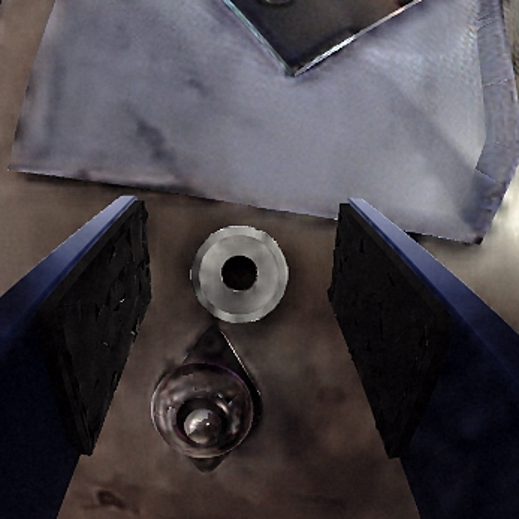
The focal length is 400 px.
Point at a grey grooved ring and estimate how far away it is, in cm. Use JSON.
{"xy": [271, 278], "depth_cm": 10.2}
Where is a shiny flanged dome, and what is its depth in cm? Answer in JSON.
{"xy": [219, 383], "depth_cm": 10.5}
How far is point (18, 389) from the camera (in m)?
0.04
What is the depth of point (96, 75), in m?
0.11
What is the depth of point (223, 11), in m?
0.11
